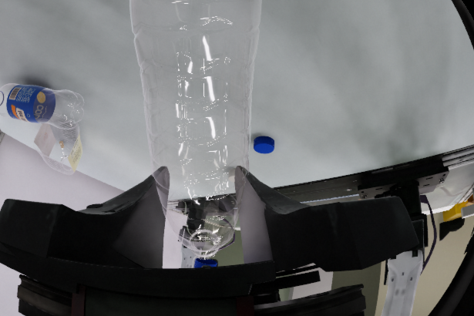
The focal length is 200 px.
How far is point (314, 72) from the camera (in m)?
0.164
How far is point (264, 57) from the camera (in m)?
0.163
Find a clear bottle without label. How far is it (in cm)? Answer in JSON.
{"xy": [192, 59], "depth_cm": 6.5}
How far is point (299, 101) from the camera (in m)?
0.203
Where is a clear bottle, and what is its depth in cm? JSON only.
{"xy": [61, 110], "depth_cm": 21.1}
